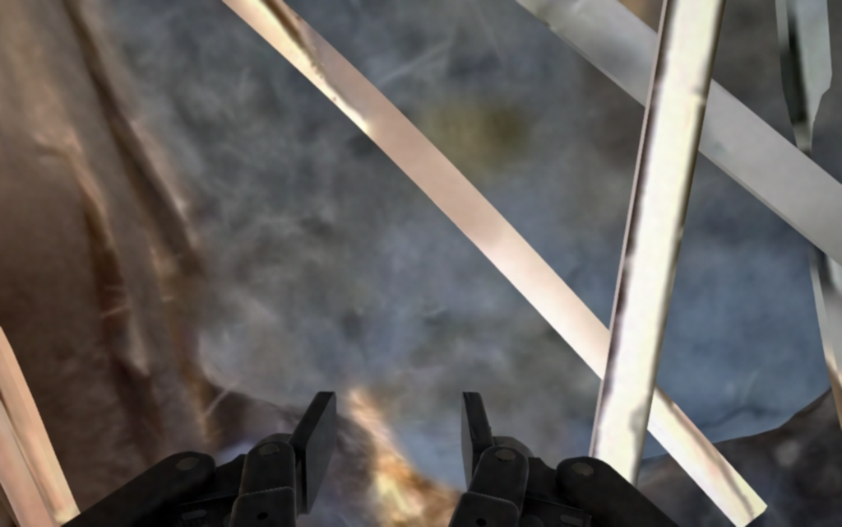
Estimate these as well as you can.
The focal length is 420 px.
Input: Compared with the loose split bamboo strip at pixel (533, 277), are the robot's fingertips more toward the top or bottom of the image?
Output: bottom
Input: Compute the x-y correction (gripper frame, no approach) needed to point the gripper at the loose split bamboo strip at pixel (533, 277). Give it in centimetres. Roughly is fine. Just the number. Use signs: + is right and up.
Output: 7, 4
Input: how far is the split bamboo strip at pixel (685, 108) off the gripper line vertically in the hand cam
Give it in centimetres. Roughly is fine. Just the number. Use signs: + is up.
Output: 13
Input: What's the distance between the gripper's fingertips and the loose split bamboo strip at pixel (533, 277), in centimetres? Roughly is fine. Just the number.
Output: 12
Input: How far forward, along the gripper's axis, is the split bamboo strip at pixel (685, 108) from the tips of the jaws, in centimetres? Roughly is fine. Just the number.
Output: 8
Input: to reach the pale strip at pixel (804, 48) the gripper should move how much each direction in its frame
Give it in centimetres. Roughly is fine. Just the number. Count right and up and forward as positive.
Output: 22, 16, 10
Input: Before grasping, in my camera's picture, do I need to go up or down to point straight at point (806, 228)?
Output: up
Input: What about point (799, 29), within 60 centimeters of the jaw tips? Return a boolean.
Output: true
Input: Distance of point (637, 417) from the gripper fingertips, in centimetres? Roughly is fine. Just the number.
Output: 16
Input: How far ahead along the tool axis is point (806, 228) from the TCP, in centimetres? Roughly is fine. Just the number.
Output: 9
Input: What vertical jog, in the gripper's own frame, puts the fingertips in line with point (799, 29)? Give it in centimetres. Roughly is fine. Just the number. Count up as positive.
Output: 17
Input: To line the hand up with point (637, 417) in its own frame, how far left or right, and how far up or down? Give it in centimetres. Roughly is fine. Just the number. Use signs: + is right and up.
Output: 13, -4
